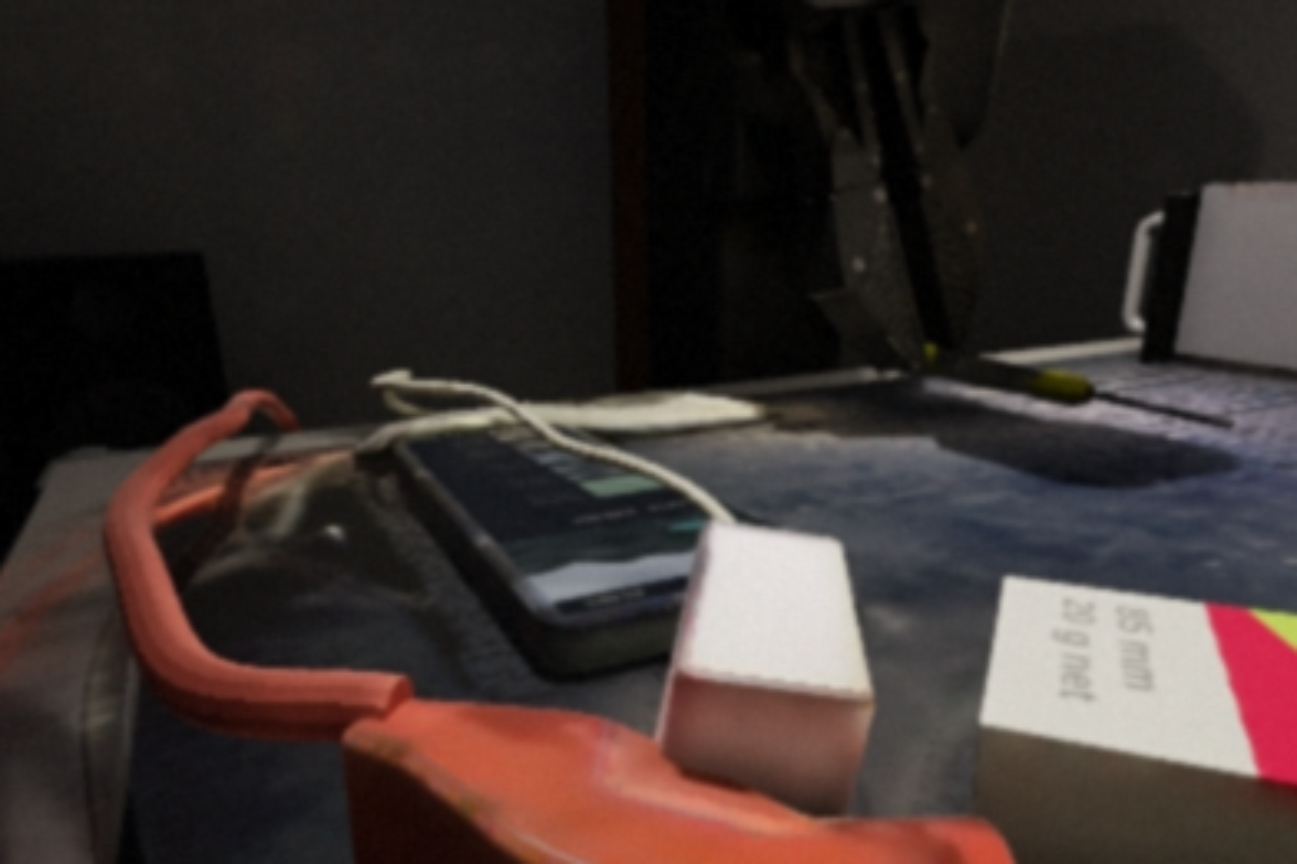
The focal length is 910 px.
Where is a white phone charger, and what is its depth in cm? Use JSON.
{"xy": [765, 600], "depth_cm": 12.0}
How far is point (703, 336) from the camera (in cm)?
92.9
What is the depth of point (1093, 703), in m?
0.127
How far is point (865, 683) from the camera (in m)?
0.101
